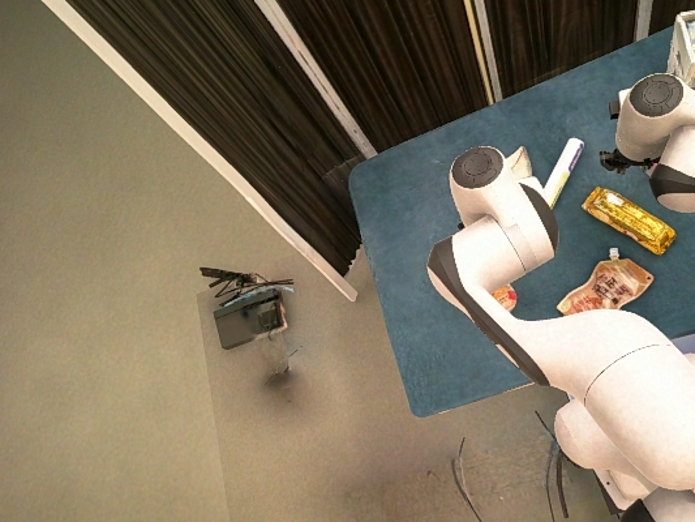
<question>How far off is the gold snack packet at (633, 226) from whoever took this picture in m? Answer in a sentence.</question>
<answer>The gold snack packet at (633, 226) has a depth from the camera of 1.25 metres.</answer>
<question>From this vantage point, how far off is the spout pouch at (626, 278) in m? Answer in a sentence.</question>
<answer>Judging by eye, the spout pouch at (626, 278) is 1.24 metres from the camera.</answer>
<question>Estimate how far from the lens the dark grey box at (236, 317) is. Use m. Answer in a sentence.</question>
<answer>The distance from the camera to the dark grey box at (236, 317) is 2.38 metres.</answer>
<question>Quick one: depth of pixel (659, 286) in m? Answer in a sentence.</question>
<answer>The depth of pixel (659, 286) is 1.23 metres.</answer>
